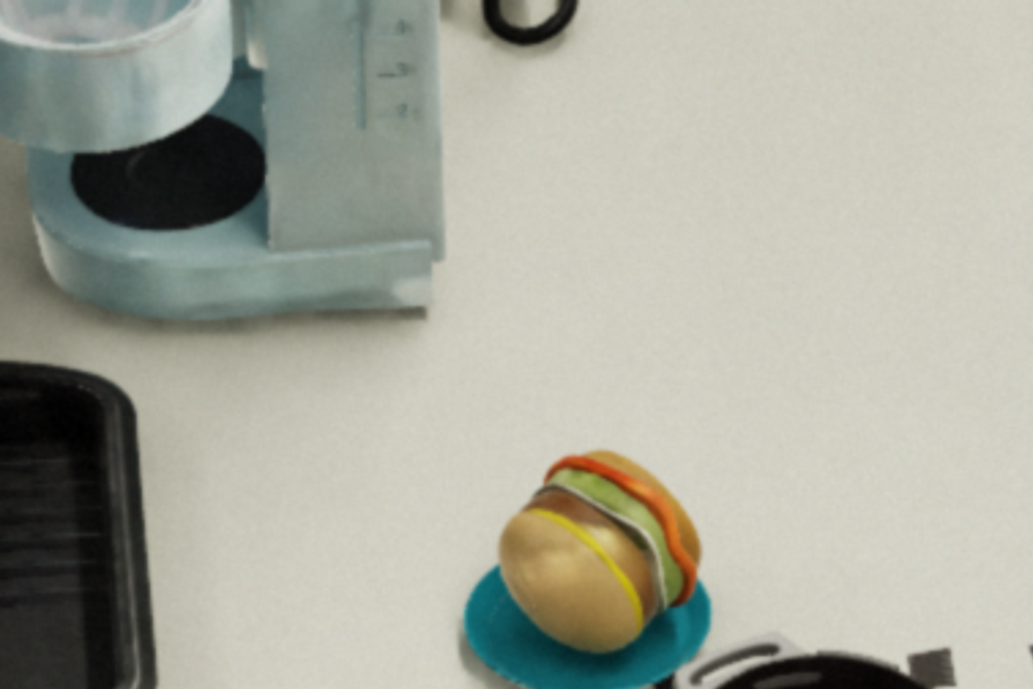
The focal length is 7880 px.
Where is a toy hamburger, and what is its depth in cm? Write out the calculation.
Location: (597, 589)
Edge pixels: (532, 620), (666, 486)
Size in pixels = sqrt((666 - 532)^2 + (620 - 486)^2) = 190 px
Real size ≈ 7.6 cm
Distance from the camera = focal length * real size / size in pixels = 7880 * 7.6 / 190 = 315.2 cm
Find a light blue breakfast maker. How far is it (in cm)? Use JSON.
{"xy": [318, 135], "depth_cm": 326.9}
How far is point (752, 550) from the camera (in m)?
3.202
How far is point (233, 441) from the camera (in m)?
3.276
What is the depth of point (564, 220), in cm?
338.2
